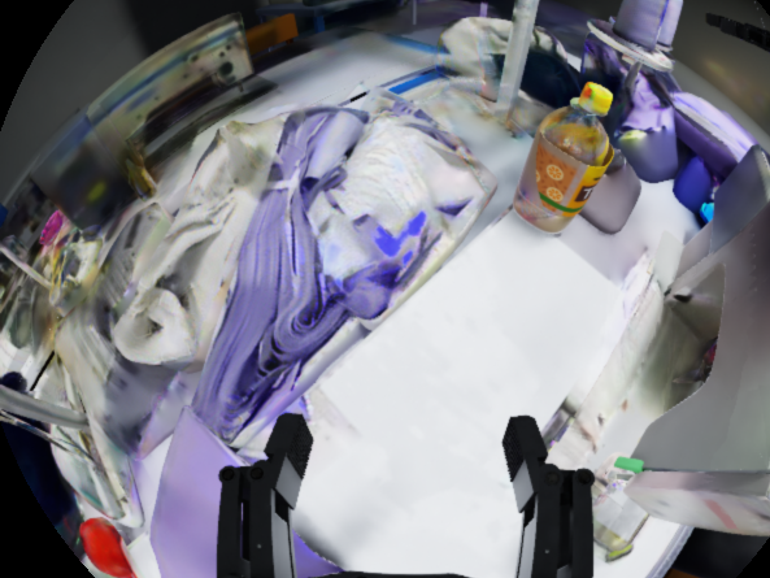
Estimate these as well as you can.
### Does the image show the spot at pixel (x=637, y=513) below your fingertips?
yes

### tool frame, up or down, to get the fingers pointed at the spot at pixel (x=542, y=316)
down

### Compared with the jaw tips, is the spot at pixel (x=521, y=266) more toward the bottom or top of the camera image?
top

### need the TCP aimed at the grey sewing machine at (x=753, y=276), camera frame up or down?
up

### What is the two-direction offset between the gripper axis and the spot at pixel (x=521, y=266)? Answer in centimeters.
13.3 right and 5.6 down

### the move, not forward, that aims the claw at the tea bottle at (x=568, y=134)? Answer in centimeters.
16.5 right and 10.7 up

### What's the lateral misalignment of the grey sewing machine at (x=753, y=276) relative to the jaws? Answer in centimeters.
30.7 right

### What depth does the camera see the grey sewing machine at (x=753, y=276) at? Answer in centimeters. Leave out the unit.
14.9

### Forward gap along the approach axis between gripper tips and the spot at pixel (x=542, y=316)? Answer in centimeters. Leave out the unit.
20.9

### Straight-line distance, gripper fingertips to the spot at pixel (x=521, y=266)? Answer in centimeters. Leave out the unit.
29.9

